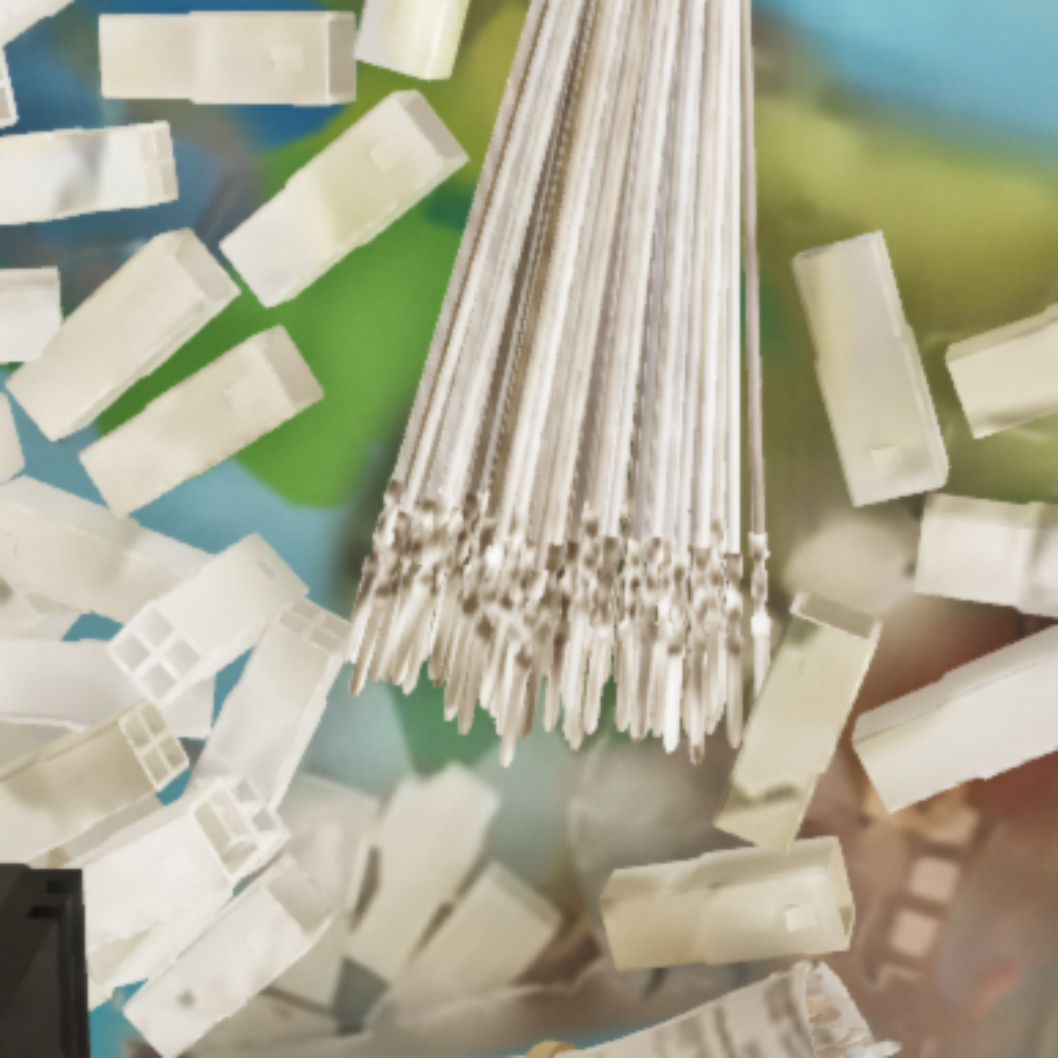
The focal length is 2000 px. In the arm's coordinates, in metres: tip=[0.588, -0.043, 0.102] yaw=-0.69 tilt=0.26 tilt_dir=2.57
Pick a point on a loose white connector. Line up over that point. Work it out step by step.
Loose white connector: at (993, 368)
Where the gripper would land: (756, 625)
Error right in the picture ≈ 0.023 m
Error up in the picture ≈ 0.030 m
Picture right, in the arm's axes = (cos(yaw), sin(yaw)) = (cos(-0.69), sin(-0.69)) = (0.771, -0.637)
Picture up, in the arm's axes = (-sin(yaw), cos(yaw)) = (0.637, 0.771)
Move = error right * picture right + error up * picture up = 0.023 * (0.771, -0.637) + 0.030 * (0.637, 0.771) = (0.037, 0.008) m
New position = tip + move = (0.588, -0.043) + (0.037, 0.008) = (0.625, -0.035) m
Length of the move = sqrt(0.037^2 + 0.008^2) = 0.038 m
Lined up to begin with (within 0.02 m)? 0.038 >= 0.02, so no
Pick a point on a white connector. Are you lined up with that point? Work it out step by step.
White connector: at (127, 45)
Where the gripper would land: (756, 625)
Error right in the picture ≈ -0.069 m
Error up in the picture ≈ 0.061 m
Picture right, in the arm's axes = (cos(yaw), sin(yaw)) = (cos(-0.69), sin(-0.69)) = (0.771, -0.637)
Picture up, in the arm's axes = (-sin(yaw), cos(yaw)) = (0.637, 0.771)
Move = error right * picture right + error up * picture up = -0.069 * (0.771, -0.637) + 0.061 * (0.637, 0.771) = (-0.014, 0.091) m
New position = tip + move = (0.588, -0.043) + (-0.014, 0.091) = (0.574, 0.048) m
Length of the move = sqrt((-0.014)^2 + 0.091^2) = 0.092 m
Lined up (within 0.02 m)? 0.092 >= 0.02, so no
